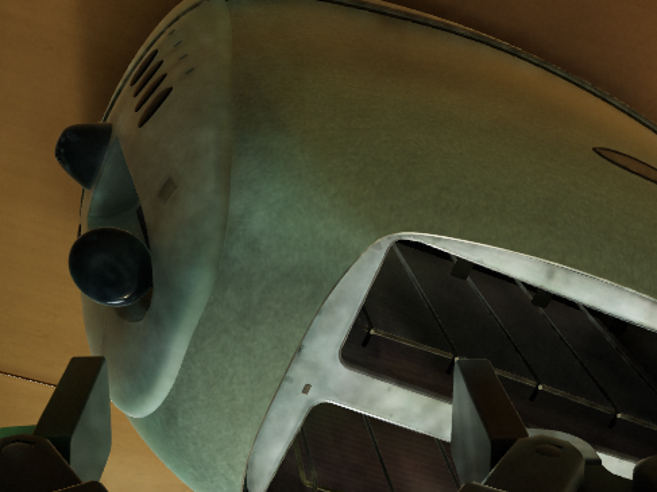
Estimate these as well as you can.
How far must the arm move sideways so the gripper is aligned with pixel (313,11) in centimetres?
Around 1.3cm right.
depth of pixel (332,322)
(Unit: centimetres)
Around 24.8cm.
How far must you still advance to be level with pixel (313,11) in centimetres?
About 14.9cm, forward only.
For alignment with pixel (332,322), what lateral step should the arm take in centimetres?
Around 1.4cm right.
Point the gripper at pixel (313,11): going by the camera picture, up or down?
Needs to go up.
